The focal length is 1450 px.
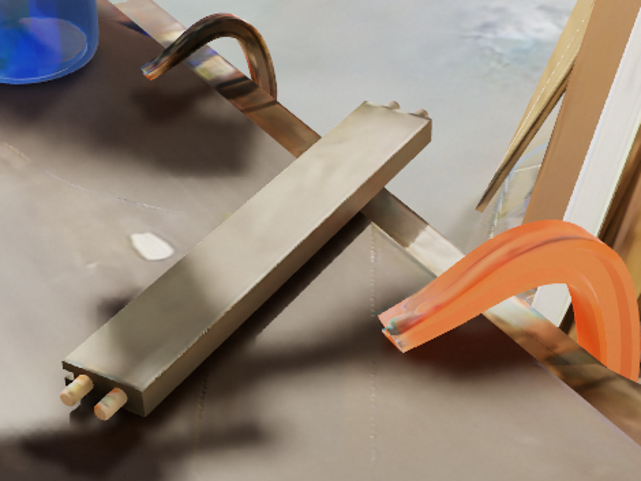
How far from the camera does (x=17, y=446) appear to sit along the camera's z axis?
2.143 feet

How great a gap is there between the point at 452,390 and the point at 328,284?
10.4cm

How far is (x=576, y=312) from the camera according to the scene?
2.509ft

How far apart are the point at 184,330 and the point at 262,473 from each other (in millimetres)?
93

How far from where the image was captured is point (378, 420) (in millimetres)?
660

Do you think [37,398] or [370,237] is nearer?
[37,398]

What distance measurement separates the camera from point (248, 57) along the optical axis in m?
0.968

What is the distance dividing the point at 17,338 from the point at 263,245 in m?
0.132

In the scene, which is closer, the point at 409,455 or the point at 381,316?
the point at 409,455

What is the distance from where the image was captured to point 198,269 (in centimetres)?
73.6

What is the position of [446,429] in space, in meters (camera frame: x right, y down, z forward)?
(0.057, 0.086, 0.654)

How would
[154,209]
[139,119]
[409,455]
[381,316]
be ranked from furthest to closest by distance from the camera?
[139,119], [154,209], [381,316], [409,455]

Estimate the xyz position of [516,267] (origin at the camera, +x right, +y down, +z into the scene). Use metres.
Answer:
(0.097, 0.014, 0.715)

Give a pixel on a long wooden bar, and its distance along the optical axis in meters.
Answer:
(386, 138), 0.839 meters

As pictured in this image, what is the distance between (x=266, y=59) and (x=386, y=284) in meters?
0.278

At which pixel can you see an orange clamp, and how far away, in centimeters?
(596, 296), 75.0 centimeters

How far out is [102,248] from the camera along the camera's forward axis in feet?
2.560

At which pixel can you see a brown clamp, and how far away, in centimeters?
[195, 41], 93.8 centimeters

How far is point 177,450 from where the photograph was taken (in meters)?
0.648

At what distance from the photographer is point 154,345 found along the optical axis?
685 mm
